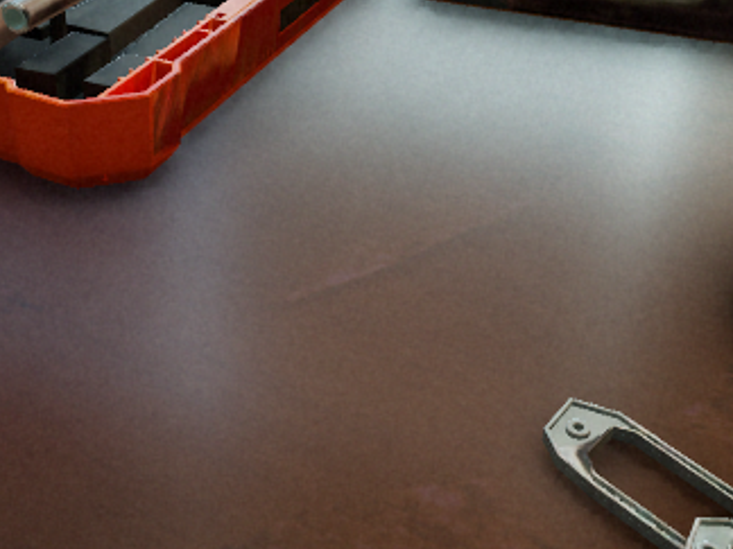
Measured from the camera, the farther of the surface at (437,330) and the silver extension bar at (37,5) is the silver extension bar at (37,5).
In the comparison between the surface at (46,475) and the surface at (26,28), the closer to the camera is the surface at (46,475).
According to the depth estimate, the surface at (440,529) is 16.2 cm from the camera.
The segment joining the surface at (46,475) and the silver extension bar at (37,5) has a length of 11.4 cm.
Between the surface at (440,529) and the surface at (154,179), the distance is 10.4 cm.
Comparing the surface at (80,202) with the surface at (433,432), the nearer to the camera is the surface at (433,432).
